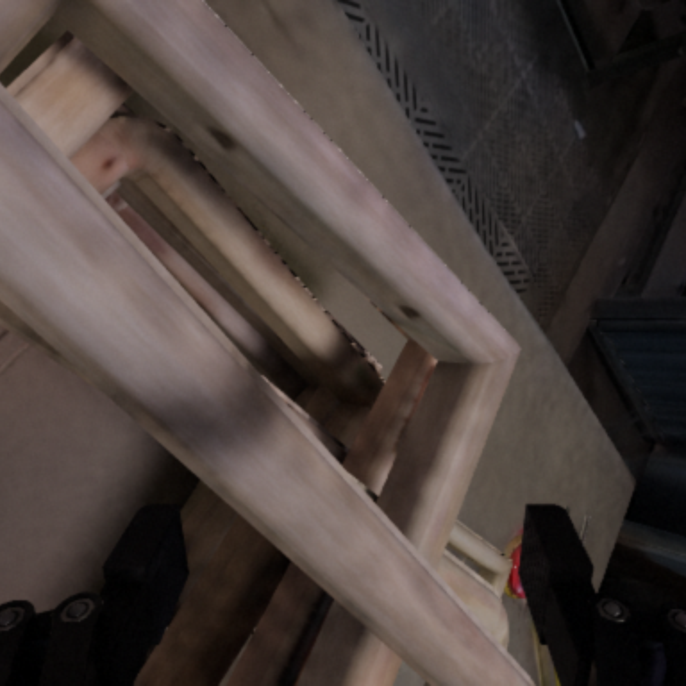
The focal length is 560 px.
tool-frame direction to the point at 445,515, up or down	down
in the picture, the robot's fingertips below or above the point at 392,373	below
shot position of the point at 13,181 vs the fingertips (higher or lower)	higher
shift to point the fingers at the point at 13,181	left: 8.0 cm, up: 6.9 cm
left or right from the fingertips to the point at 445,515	right
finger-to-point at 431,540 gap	18.9 cm
